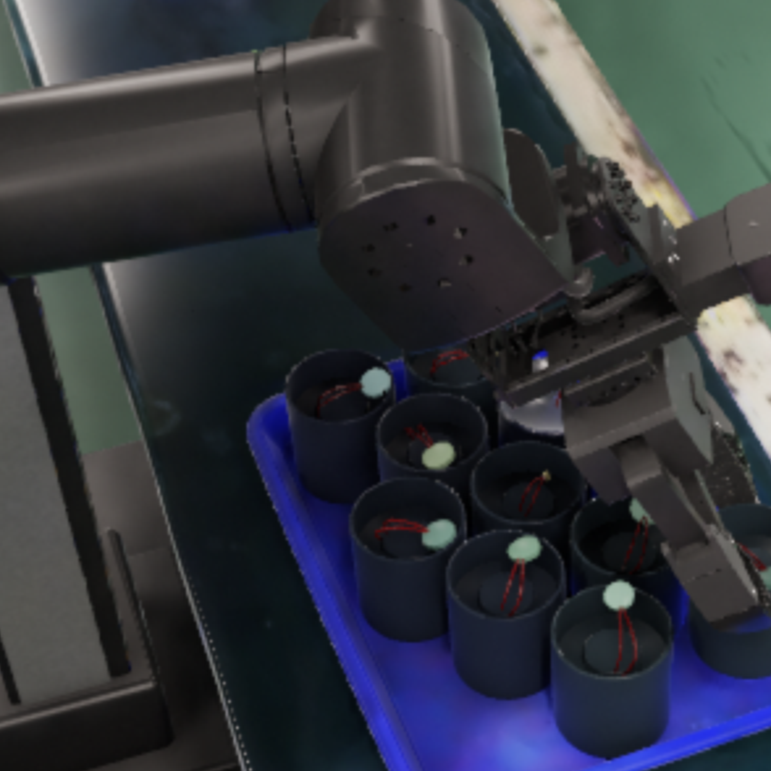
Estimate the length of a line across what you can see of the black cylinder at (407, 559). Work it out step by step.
True size ≈ 9.0 cm
Edges: (407, 477), (407, 641)
Apparent size = 641 - 477 = 164 px
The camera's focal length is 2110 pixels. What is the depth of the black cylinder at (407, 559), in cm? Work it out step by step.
Depth = focal length · true size / apparent size = 2110 · 9.0 / 164 = 115.8 cm
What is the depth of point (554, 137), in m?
1.485
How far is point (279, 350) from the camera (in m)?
1.338
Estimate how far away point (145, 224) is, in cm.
83.7
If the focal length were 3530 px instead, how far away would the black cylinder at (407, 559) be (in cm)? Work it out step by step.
Depth = focal length · true size / apparent size = 3530 · 9.0 / 164 = 193.7 cm
